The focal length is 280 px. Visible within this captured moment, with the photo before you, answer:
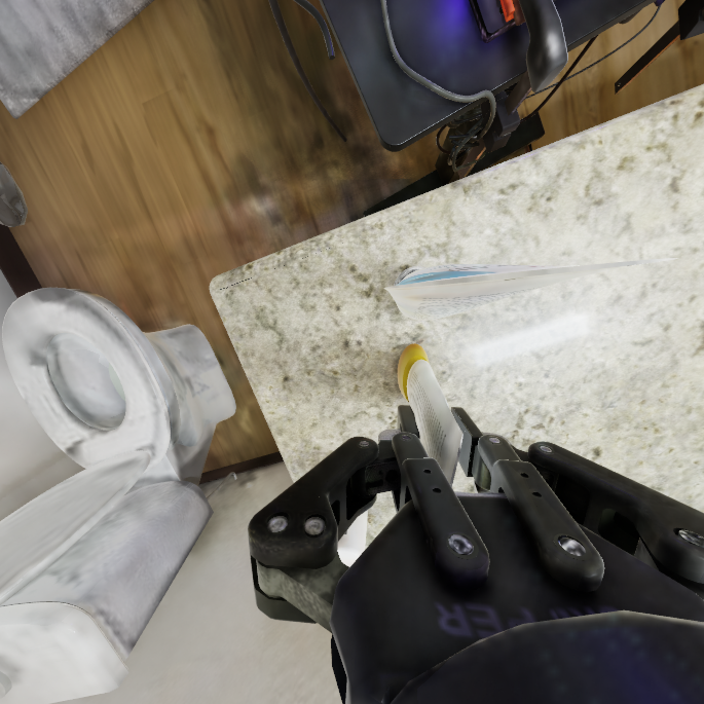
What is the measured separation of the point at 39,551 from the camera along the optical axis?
511mm

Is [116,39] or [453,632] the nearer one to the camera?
[453,632]

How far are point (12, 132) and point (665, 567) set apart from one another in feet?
6.126

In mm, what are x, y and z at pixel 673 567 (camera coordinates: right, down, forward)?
(83, 55, 64)

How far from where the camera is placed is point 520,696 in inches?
1.04

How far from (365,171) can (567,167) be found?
3.066 feet

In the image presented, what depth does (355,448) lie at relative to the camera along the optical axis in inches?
4.35

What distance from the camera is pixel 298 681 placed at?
404 millimetres

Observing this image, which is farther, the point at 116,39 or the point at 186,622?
the point at 116,39

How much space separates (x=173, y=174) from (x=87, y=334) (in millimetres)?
675

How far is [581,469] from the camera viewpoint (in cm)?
9.5

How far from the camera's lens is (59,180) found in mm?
1145

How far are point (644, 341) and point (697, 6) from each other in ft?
1.423

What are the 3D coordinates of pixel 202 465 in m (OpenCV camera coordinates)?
(-0.496, 0.390, 0.972)

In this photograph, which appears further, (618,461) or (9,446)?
(9,446)

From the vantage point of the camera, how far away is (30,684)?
0.492 meters

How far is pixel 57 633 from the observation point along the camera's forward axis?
1.510 ft
